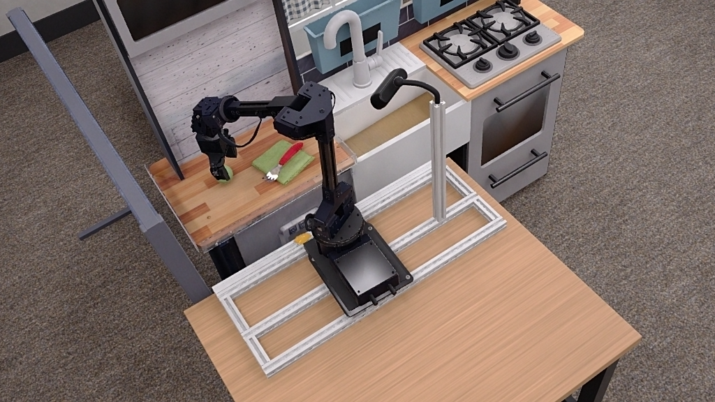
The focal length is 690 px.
Tell me the distance from the camera to the tap spout at (330, 33). Round it.
153 cm
Camera-to-red handled fork at (295, 149) range? Round it.
157 cm
From where the camera sits, does the spot at pixel (678, 71) lie nearer than the oven door at (519, 125)?
no
depth from camera for the spot at pixel (112, 139)
Round it.
246 cm
Straight-line distance, the oven door at (519, 125) to the tap spout at (330, 33)? Round it.
63 cm
depth from camera for the spot at pixel (475, 203)
Round it.
144 cm
